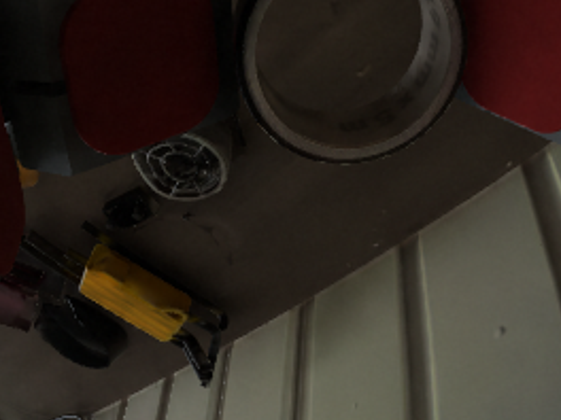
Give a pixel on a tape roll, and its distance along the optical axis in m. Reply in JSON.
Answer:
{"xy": [381, 119], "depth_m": 0.125}

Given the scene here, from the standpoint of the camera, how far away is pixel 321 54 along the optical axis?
0.749 ft

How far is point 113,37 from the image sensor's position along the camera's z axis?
9.4 cm

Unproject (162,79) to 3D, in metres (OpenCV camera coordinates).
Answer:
(-0.022, -0.024, 0.104)

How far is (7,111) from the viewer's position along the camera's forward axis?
98 mm

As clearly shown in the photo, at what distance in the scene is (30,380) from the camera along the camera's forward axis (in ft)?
1.666

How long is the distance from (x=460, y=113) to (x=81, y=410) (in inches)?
18.68

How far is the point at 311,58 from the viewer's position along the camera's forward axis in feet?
0.755

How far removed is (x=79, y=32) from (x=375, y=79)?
0.164 meters

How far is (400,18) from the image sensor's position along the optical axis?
0.698 ft

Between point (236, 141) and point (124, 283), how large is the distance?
11.0cm

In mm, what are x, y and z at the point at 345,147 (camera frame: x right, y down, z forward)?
(13, -13, 118)

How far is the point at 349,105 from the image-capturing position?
24.5cm

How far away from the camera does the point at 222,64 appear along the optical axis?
0.115 metres

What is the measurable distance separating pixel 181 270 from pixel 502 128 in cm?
19.9
